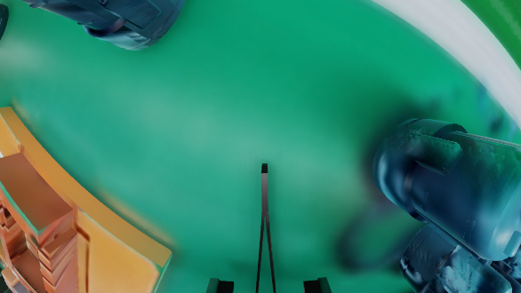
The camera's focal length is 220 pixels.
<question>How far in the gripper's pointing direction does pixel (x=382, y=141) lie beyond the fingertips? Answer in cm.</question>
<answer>2.3 cm more.</answer>
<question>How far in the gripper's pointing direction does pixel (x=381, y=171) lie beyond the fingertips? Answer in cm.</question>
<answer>1.1 cm more.</answer>
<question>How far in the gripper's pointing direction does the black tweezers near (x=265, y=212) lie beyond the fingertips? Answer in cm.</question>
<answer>1.4 cm more.</answer>
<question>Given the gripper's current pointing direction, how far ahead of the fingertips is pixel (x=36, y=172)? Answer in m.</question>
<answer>That'd be 0.007 m.</answer>
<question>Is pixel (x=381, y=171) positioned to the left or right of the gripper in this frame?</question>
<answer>Right, judging by the image.</answer>
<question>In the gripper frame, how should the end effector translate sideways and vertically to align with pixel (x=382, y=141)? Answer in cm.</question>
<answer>You'd move 5.4 cm right and 7.5 cm up.</answer>
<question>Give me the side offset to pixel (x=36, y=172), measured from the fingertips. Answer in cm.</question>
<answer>14.4 cm left.</answer>
